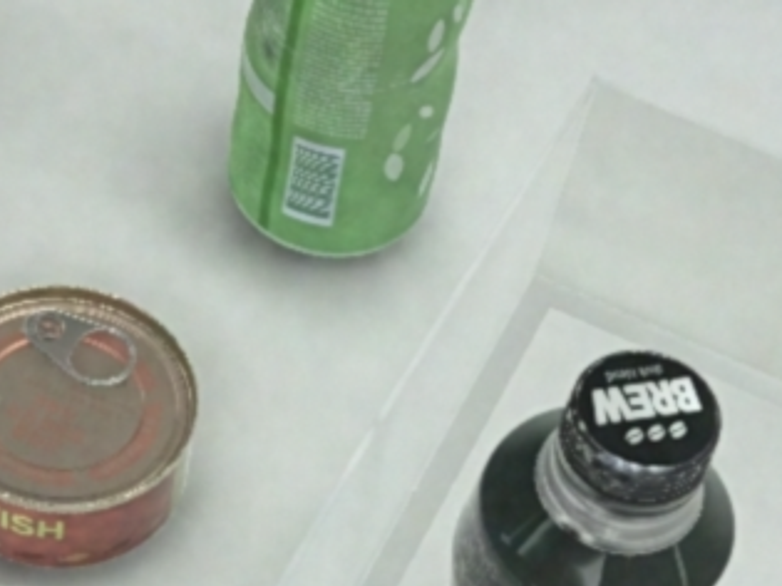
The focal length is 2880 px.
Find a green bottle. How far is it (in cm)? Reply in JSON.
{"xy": [378, 80], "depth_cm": 79.6}
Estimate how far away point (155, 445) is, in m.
0.789
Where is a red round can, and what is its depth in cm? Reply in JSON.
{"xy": [18, 450], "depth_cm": 78.3}
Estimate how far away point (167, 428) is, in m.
0.792
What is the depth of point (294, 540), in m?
0.813
